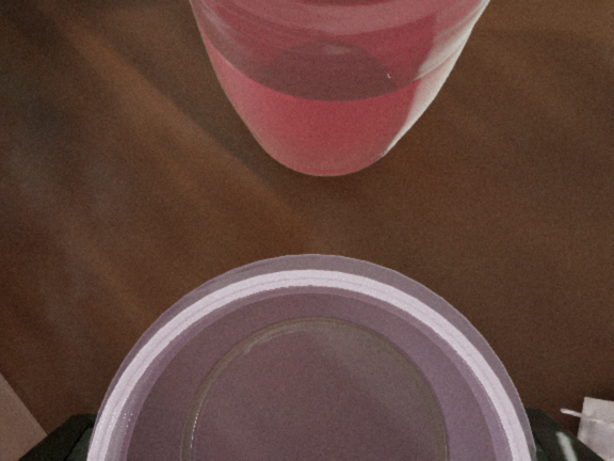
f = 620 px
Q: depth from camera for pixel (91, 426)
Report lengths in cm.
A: about 9.7 cm
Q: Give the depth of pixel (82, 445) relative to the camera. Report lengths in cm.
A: about 9.1 cm
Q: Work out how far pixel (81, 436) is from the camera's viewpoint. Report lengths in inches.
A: about 3.7 in
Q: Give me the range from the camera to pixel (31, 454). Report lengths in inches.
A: about 3.4 in
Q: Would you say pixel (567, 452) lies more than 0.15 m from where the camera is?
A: nope
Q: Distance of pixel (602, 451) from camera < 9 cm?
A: nope
